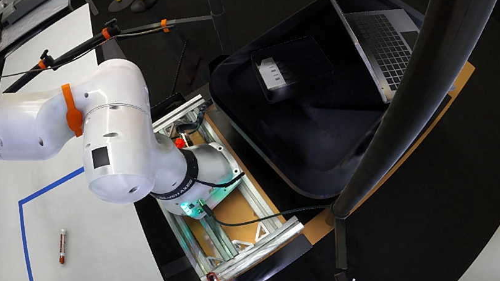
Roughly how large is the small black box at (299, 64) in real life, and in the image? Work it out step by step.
Physical size ≈ 16.2 cm
Edge pixels: (257, 79), (326, 56)
Apparent size = sqrt((326 - 257)^2 + (79 - 56)^2) = 73 px
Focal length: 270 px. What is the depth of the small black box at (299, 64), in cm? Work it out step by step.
Depth = focal length * physical size / apparent size = 270 * 16.2 / 73 = 59.9 cm
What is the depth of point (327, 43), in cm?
65.2
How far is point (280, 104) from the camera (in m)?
0.579
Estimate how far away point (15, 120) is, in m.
0.301
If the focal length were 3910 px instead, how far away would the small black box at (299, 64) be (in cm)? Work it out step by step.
Depth = focal length * physical size / apparent size = 3910 * 16.2 / 73 = 867.7 cm
